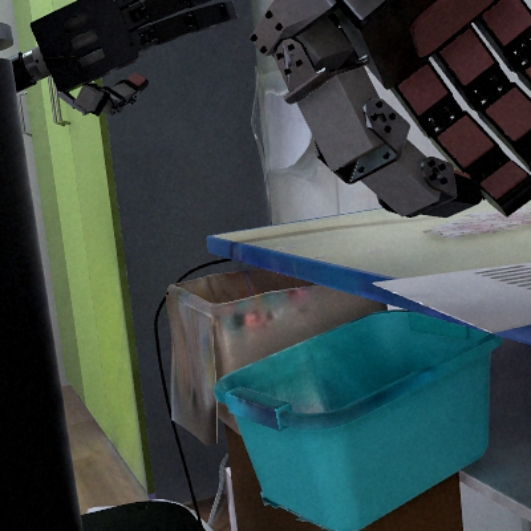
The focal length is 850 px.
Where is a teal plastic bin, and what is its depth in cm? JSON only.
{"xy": [373, 424], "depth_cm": 61.2}
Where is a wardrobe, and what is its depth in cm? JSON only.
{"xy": [89, 166], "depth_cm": 209.2}
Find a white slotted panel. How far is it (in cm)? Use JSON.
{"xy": [503, 292], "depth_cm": 55.8}
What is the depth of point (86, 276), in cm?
237.8
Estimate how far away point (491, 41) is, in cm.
55.4
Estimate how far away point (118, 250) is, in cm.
194.6
